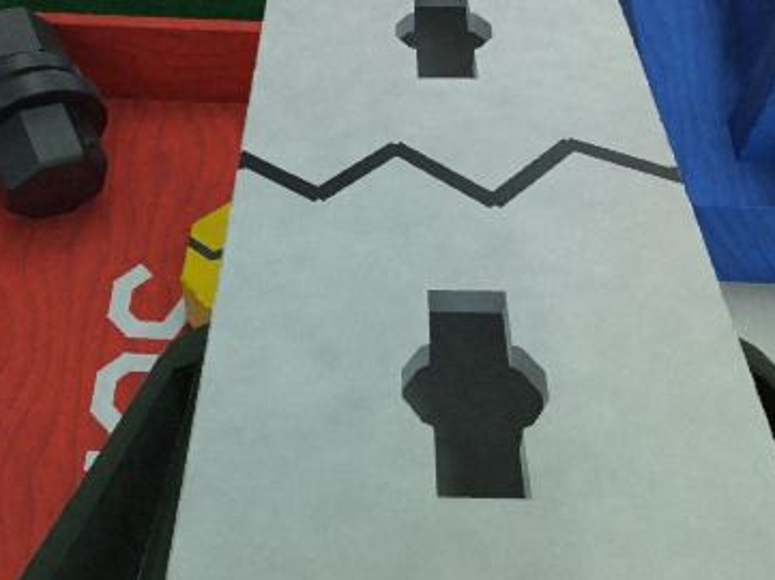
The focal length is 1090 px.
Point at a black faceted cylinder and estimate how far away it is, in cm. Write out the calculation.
Pixel: (33, 110)
Edge pixels: (13, 8), (44, 219)
Size in pixels = √((44 - 13)² + (219 - 8)²) = 213 px
Physical size ≈ 5.3 cm
Distance = focal length · physical size / size in pixels = 1090 · 5.3 / 213 = 27.1 cm
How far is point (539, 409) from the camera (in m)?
0.150
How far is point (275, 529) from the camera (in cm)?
9.1
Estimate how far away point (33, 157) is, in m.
0.258
